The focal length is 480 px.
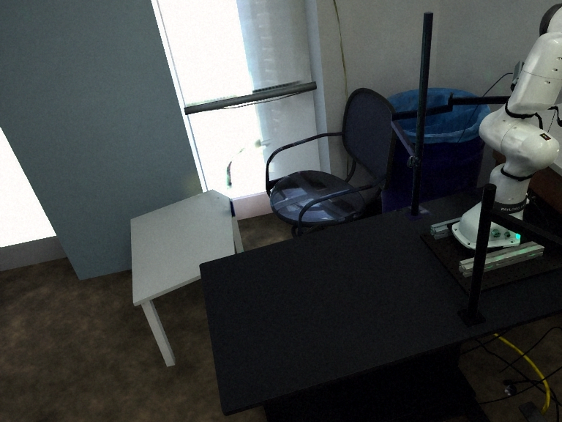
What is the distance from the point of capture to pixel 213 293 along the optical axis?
1615mm

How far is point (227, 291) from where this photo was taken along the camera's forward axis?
1612 mm

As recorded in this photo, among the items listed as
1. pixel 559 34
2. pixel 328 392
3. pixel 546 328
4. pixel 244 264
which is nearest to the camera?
pixel 559 34

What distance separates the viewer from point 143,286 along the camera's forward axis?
208.1cm

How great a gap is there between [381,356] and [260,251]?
617 millimetres

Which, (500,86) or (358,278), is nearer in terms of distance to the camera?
(358,278)

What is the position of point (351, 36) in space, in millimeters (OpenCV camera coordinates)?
(350, -862, 2370)

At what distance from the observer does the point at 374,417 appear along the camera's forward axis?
1.743m

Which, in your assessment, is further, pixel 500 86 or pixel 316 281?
pixel 500 86

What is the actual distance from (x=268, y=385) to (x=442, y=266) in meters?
0.693

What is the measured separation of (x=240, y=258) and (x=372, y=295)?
19.75 inches

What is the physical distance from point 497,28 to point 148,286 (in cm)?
200.4

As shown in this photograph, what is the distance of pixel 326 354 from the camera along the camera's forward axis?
1.353 m

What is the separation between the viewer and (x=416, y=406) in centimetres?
175.8

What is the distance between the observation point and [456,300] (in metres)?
1.449

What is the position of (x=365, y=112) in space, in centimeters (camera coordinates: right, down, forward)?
(41.6, -48.5, 235.3)

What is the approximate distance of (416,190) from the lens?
5.693ft
